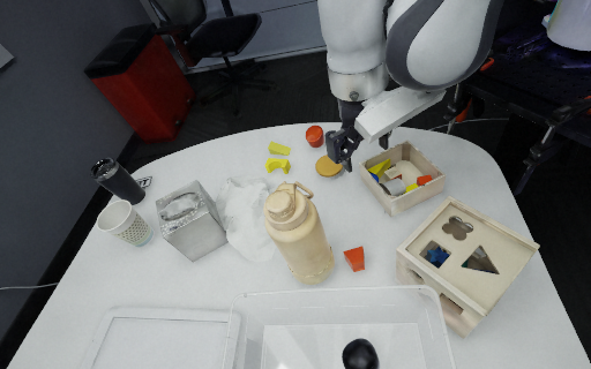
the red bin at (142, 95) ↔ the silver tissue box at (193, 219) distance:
167.9 cm.
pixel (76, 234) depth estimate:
177.2 cm.
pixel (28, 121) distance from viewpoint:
155.7 cm.
